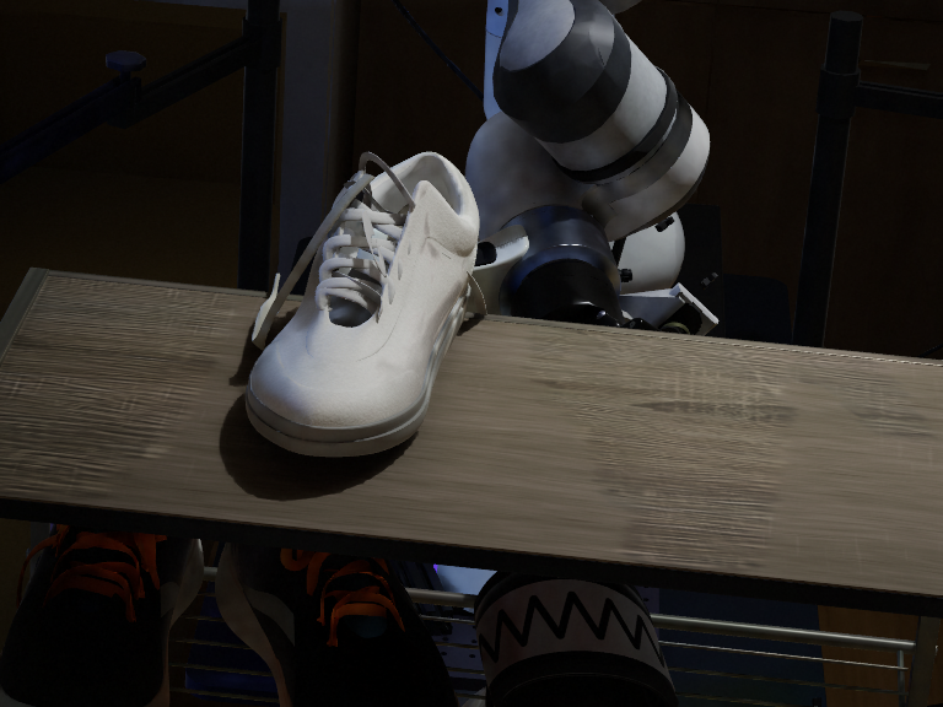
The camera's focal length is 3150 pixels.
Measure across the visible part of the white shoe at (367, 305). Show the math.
True size: about 11.3 cm
Edges: (297, 263), (446, 352)
Size in the image = sqrt((446 - 297)^2 + (352 - 263)^2) = 174 px
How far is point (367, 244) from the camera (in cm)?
194.3
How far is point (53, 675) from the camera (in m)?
1.90
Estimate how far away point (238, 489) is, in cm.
184.3
